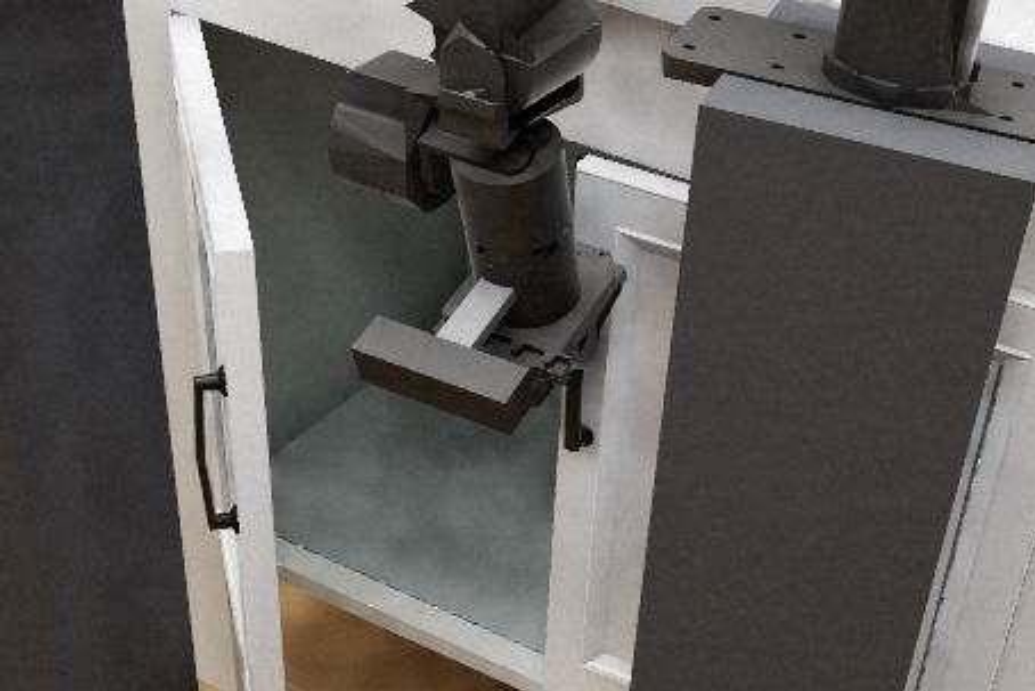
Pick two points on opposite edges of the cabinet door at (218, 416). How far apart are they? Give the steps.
True size ≈ 3.9 cm
Edges: (194, 418), (264, 413)
Apparent size = √((264 − 194)² + (418 − 413)²) = 70 px
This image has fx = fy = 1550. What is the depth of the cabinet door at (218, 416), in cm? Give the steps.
Distance from the camera = focal length × true size / apparent size = 1550 × 3.9 / 70 = 86.4 cm
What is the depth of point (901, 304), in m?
0.656
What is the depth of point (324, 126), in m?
1.254
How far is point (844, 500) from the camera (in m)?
0.720
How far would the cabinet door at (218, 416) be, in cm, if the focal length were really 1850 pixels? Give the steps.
Distance from the camera = focal length × true size / apparent size = 1850 × 3.9 / 70 = 103.1 cm
